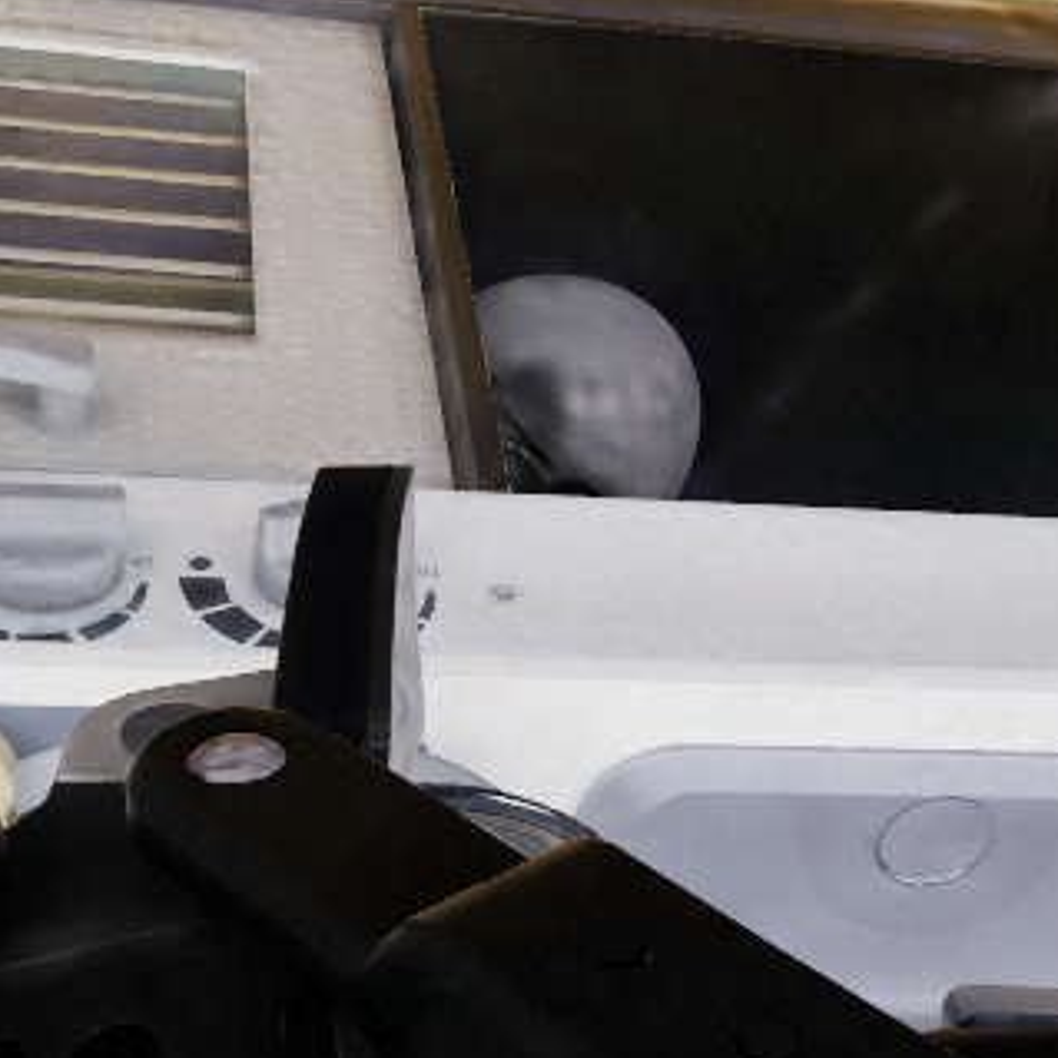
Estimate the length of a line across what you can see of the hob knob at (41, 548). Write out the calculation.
True span ≈ 3.1 cm
Edge pixels: (41, 485), (41, 612)
Apparent span = 612 − 485 = 127 px
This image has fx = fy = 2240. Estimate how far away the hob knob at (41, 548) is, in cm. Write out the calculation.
Distance = focal length × true span / apparent span = 2240 × 3.1 / 127 = 54.7 cm
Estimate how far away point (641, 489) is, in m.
0.926
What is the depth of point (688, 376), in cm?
94.5
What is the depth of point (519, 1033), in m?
0.092
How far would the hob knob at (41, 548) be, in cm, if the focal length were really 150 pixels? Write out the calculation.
Distance = focal length × true span / apparent span = 150 × 3.1 / 127 = 3.7 cm
